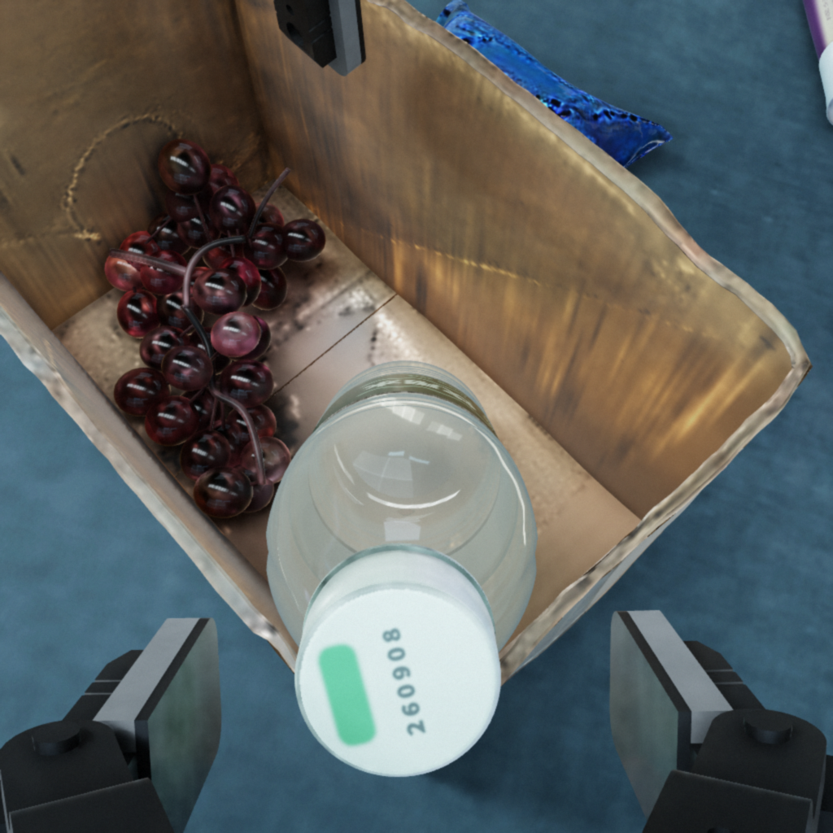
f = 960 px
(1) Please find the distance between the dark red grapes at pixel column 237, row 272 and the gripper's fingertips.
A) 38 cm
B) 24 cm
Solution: B
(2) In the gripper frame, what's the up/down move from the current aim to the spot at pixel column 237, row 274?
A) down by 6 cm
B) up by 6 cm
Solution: B
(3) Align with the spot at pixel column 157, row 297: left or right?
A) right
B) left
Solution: B
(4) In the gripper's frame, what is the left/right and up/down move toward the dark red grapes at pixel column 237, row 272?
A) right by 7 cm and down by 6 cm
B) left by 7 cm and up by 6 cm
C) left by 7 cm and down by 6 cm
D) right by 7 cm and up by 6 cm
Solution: B
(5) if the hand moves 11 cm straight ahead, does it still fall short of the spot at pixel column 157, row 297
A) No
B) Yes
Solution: B
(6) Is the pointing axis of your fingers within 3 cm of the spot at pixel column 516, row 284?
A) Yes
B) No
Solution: B
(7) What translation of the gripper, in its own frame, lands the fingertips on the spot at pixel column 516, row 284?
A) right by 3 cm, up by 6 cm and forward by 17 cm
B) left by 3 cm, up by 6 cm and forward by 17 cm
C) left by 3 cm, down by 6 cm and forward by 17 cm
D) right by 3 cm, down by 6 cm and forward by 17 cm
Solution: A
